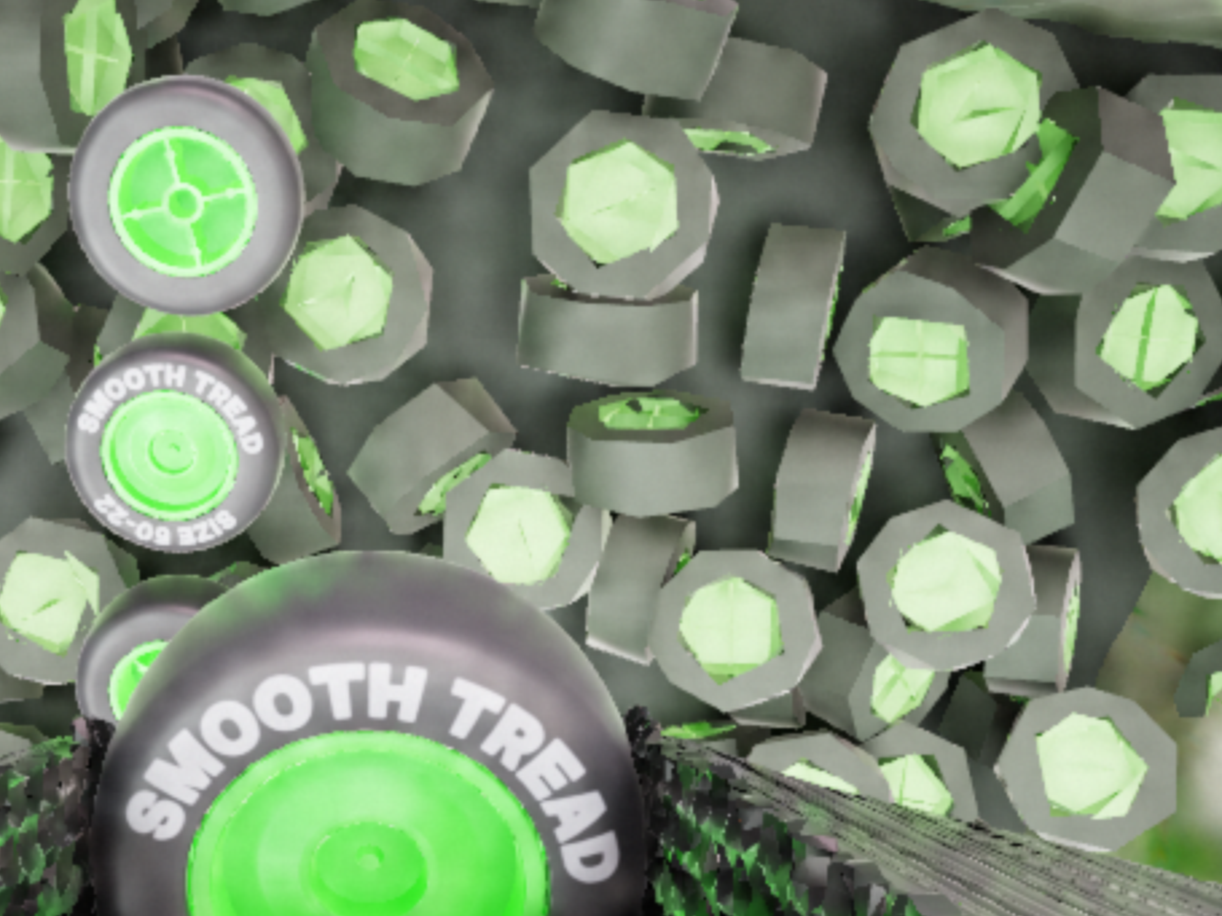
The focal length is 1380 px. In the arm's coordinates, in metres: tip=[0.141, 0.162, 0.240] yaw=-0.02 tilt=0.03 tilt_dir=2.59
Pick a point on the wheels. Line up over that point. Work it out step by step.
Wheels: at (1019, 116)
Going straight down, the gripper lands at: (419, 331)
Offset right in the picture ≈ 0.150 m
Offset up in the picture ≈ 0.056 m
Picture right, in the arm's axes = (cos(yaw), sin(yaw)) = (cos(-0.02), sin(-0.02)) = (1.000, -0.020)
Picture up, in the arm's axes = (-sin(yaw), cos(yaw)) = (0.020, 1.000)
Move = offset right × picture right + offset up × picture up = 0.150 × (1.000, -0.020) + 0.056 × (0.020, 1.000) = (0.151, 0.053) m
New position = tip + move = (0.141, 0.162) + (0.151, 0.053) = (0.292, 0.215) m
Length of the move = √(0.151² + 0.053²) = 0.160 m
Lined up before the move (within 0.02 m)? 0.160 ≥ 0.02, so no
